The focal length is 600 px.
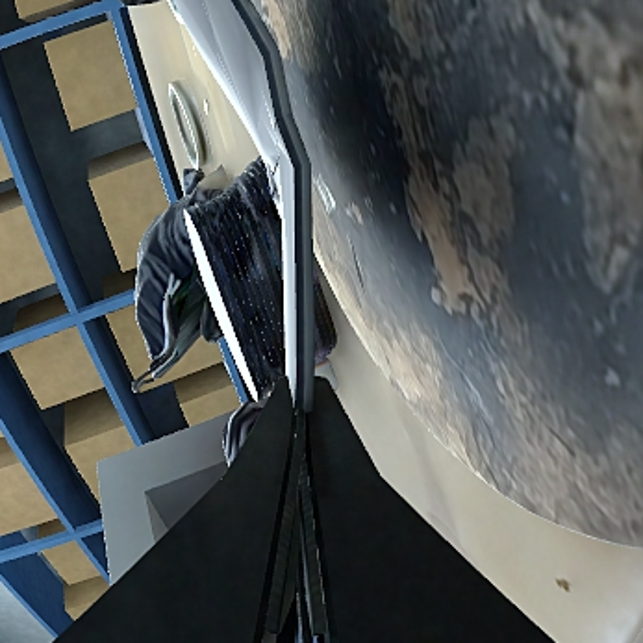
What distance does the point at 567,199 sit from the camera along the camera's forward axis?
0.089 metres

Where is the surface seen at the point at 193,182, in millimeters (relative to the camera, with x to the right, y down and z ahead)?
(-136, -146, 612)

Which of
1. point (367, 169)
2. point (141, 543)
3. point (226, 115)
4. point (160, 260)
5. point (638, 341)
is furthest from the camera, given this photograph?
point (141, 543)

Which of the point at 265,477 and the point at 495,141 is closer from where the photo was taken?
the point at 265,477

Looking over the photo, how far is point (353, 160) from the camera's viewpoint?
0.558ft

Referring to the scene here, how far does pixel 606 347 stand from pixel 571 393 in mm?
18

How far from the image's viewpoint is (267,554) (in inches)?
2.12

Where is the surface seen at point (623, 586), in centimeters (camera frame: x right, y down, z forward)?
(8.2, 7.5, 14.0)

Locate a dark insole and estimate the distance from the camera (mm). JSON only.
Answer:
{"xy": [236, 63], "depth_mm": 111}

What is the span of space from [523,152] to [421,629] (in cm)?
7.8

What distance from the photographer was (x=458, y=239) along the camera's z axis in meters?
0.130

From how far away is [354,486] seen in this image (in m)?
0.067

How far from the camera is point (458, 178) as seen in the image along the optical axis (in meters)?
0.119

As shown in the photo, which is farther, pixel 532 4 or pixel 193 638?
pixel 532 4

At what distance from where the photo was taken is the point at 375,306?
8.03 inches

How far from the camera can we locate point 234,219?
0.975 ft

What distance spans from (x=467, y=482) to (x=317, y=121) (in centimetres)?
14.8
